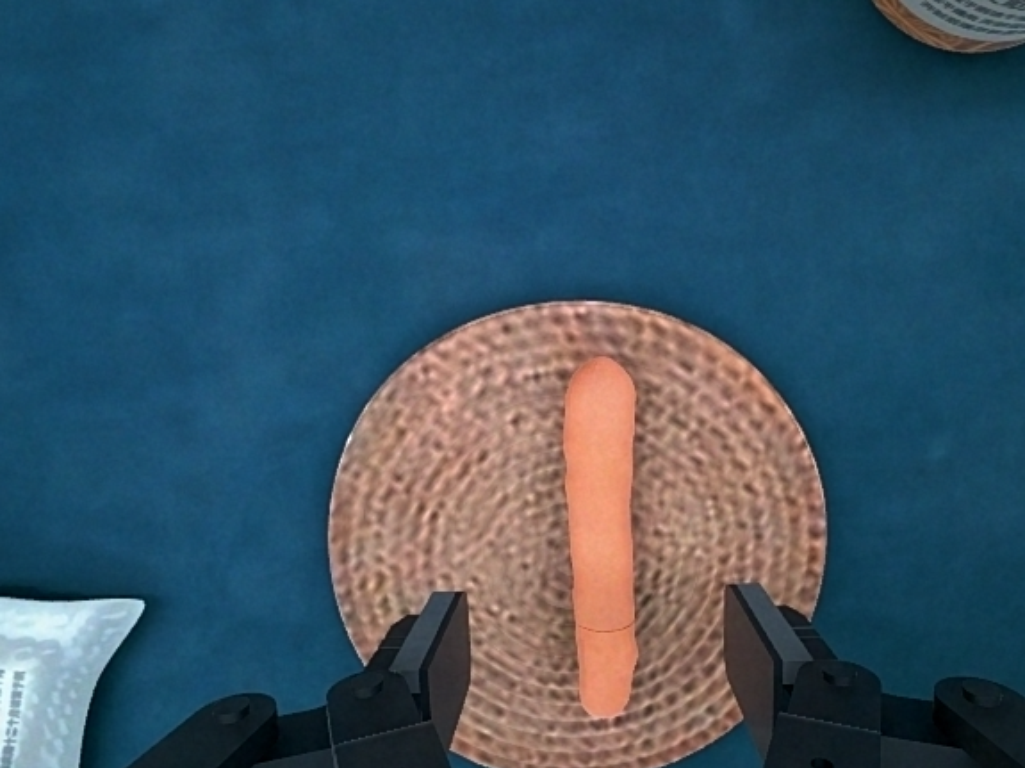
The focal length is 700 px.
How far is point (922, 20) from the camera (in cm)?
18.9
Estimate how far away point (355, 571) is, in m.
0.23
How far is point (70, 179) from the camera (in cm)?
21.4
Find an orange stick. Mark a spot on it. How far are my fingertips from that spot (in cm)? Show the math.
Where the fingertips would meet: pixel (596, 634), depth ≈ 15.0 cm
Orange stick: pixel (606, 496), depth ≈ 20.2 cm
Forward = object depth − fingertip depth = 20.2 − 15.0 = 5.2 cm
Right of the fingertips ≈ 0.5 cm
Down from the fingertips ≈ -2.5 cm
Distance = √(forward² + right² + down²) = √(5.2² + 0.5² + (-2.5)²) = 5.8 cm
